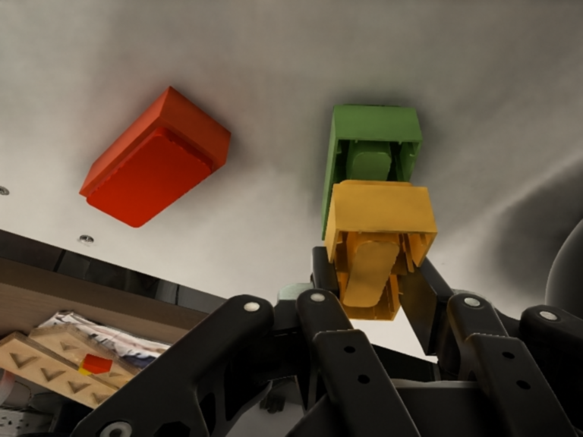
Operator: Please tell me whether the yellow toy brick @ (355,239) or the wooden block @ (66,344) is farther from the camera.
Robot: That would be the wooden block.
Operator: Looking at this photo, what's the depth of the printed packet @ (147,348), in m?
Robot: Roughly 0.57 m from the viewpoint.
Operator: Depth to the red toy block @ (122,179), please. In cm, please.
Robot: It's roughly 17 cm from the lens.
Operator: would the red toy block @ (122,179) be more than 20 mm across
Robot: Yes
